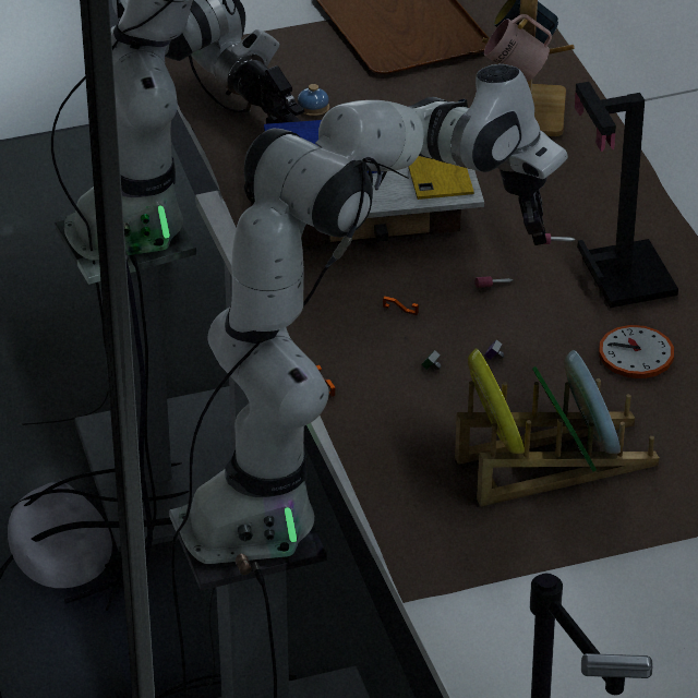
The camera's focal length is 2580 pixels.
the yellow plate near (x=481, y=376) observed depth - 13.3 feet
camera range to the sign post near (x=641, y=265) - 15.2 feet
the spot at (x=629, y=392) camera range - 14.4 feet
the wooden plate rack near (x=493, y=455) distance to camera - 13.5 feet
the light blue plate near (x=599, y=416) range from camera - 13.5 feet
front-most of the pink mug near (x=519, y=55), the spot at (x=461, y=119) - The spot at (x=461, y=119)
the clock near (x=625, y=357) depth estimate - 14.6 feet
farther from viewpoint the spot at (x=393, y=77) vs the spot at (x=372, y=421) - The spot at (x=393, y=77)
